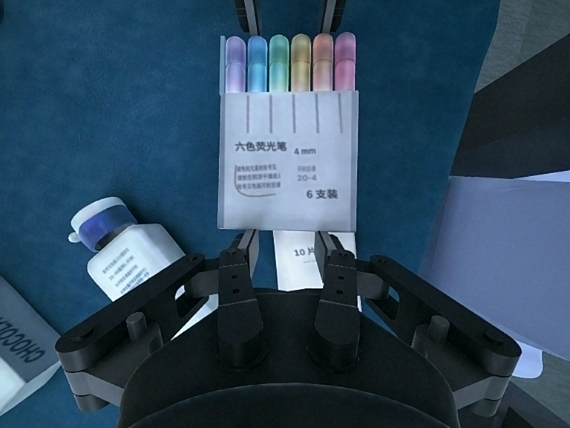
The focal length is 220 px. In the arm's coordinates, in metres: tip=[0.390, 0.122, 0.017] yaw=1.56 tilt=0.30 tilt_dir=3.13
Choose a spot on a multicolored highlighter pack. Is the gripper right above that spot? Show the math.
Multicolored highlighter pack: at (269, 151)
Where the gripper would land: (286, 234)
Error right in the image ≈ -0.012 m
Error up in the image ≈ 0.062 m
Image right, in the arm's axes = (cos(yaw), sin(yaw)) = (cos(1.56), sin(1.56)) = (0.011, 1.000)
Image up, in the arm's axes = (-sin(yaw), cos(yaw)) = (-1.000, 0.011)
Move = error right · image right + error up · image up = -0.012 · (0.011, 1.000) + 0.062 · (-1.000, 0.011) = (-0.062, -0.011) m
Goal = tip + move = (0.390, 0.122) + (-0.062, -0.011) = (0.328, 0.111) m
Length of the move = √((-0.062)² + (-0.011)²) = 0.063 m
Lined up (within 0.02 m)? 0.063 ≥ 0.02, so no
